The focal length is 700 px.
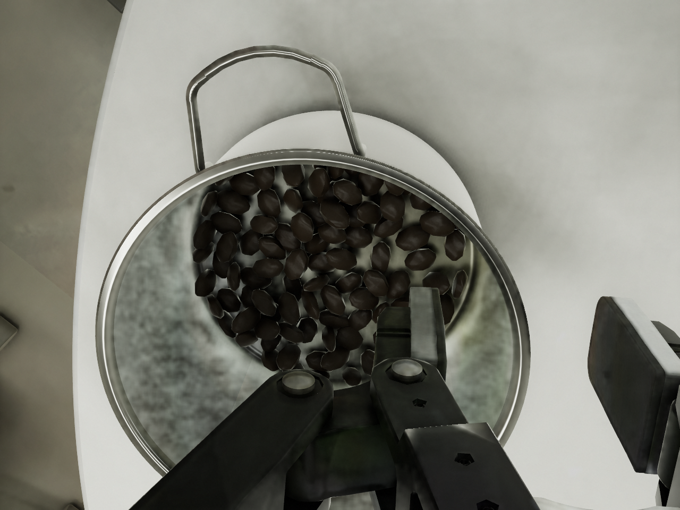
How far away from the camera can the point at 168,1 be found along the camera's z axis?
19.5 centimetres

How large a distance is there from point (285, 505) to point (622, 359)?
74 mm

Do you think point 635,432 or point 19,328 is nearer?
point 635,432

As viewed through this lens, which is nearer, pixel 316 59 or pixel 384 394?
pixel 384 394

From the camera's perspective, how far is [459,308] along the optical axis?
0.723 feet

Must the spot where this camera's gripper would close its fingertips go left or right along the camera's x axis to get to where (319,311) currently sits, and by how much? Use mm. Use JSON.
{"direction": "left", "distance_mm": 47}

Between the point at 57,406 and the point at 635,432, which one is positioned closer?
the point at 635,432

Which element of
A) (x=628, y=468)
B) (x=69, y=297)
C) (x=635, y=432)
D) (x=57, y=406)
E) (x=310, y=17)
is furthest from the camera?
(x=57, y=406)

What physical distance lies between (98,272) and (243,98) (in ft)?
0.25

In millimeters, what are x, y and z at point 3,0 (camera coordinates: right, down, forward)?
(-437, -331, 915)

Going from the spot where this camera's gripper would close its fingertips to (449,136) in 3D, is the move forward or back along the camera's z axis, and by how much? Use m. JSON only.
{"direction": "forward", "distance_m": 0.036}

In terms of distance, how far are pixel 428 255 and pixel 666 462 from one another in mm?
100

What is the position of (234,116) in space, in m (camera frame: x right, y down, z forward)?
(-0.031, -0.040, 0.206)

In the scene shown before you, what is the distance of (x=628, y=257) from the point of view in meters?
0.21

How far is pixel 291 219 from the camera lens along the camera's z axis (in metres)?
0.21

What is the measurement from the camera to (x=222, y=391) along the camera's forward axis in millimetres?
206

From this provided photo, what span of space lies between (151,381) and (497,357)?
86 mm

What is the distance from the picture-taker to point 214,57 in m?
0.20

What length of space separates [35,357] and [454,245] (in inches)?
41.32

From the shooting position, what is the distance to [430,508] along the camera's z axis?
0.09 metres

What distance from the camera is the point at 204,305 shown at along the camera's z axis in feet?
0.73

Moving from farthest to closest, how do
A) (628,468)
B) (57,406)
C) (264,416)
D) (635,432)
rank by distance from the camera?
(57,406) > (628,468) > (635,432) > (264,416)

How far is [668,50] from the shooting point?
0.625ft

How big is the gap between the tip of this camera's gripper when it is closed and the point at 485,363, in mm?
19

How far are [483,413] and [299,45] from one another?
0.11 meters

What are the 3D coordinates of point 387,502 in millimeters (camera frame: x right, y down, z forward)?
(8, 42, 120)

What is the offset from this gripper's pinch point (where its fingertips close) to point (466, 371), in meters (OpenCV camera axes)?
(-0.006, 0.015, 0.027)
